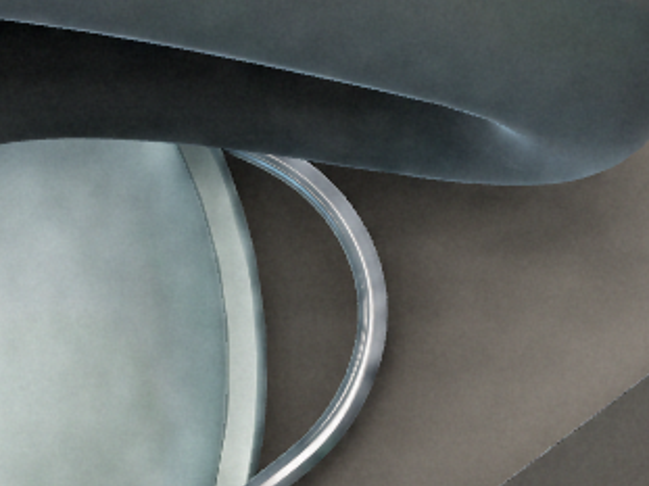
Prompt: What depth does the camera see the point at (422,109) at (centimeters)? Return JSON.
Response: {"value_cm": 23.7}

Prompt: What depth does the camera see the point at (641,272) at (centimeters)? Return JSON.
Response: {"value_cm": 31.5}

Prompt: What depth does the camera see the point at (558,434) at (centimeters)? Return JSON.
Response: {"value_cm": 31.5}

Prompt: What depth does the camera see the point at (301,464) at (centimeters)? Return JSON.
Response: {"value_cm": 31.4}

